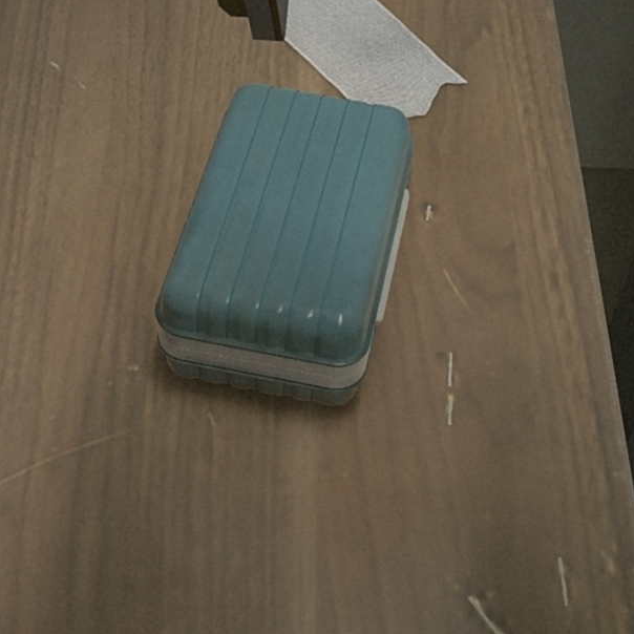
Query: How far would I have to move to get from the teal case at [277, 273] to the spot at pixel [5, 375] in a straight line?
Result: 108 millimeters.
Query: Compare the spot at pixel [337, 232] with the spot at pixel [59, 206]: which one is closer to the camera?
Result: The spot at pixel [337, 232].
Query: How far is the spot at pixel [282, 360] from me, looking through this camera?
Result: 431 millimeters.
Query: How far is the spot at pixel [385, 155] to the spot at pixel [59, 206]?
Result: 135 millimeters.
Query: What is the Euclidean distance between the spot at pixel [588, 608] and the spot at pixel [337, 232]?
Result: 150 millimeters.
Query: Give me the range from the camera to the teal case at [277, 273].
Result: 429 millimeters.
